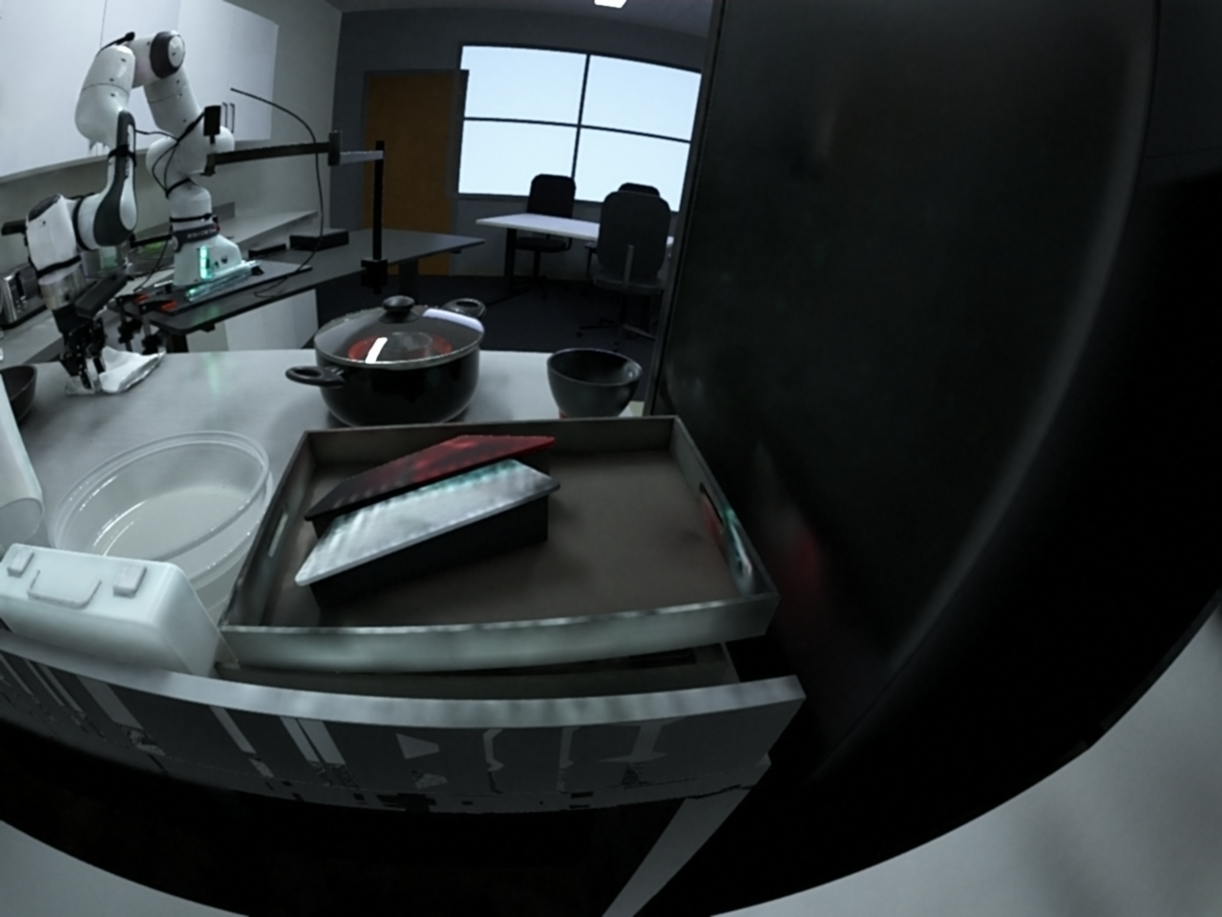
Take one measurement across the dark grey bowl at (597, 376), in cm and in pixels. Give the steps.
True size ≈ 11.8 cm
Edges: (549, 383), (638, 383)
Size in the image = 638 - 549 = 89 px
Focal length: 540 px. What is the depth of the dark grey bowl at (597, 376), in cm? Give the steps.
Depth = focal length × true size / size in the image = 540 × 11.8 / 89 = 71.6 cm
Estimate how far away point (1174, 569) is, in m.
0.450
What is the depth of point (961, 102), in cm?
24.5
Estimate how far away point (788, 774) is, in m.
0.449
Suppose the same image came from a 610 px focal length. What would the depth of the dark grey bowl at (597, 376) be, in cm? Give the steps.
Depth = focal length × true size / size in the image = 610 × 11.8 / 89 = 80.9 cm
